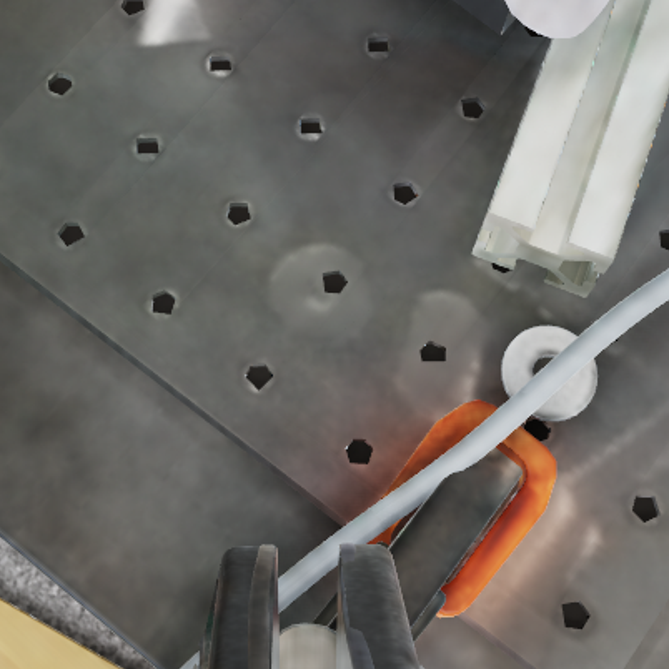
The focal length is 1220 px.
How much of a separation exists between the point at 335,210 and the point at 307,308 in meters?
0.02

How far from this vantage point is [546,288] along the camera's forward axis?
257mm

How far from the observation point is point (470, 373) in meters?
0.25

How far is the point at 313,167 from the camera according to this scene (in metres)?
0.26

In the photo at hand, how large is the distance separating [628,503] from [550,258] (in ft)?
0.16

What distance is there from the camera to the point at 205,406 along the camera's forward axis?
24.9 cm

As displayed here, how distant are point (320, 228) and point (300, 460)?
0.161 feet

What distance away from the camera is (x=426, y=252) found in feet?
0.85

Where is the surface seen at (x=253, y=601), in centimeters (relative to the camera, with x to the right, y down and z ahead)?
(-0.9, 2.8, 13.3)

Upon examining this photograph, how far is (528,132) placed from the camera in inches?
9.44

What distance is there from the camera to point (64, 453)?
25.8cm

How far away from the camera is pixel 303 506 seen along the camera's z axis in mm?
257

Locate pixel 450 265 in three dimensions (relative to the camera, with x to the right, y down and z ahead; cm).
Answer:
(2.4, -1.5, 25.8)

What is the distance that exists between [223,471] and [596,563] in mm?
77

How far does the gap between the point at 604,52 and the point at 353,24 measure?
5.6cm

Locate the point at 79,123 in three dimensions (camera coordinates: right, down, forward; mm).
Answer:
(-56, -46, 265)

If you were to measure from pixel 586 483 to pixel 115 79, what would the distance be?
0.433 feet

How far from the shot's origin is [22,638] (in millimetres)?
946
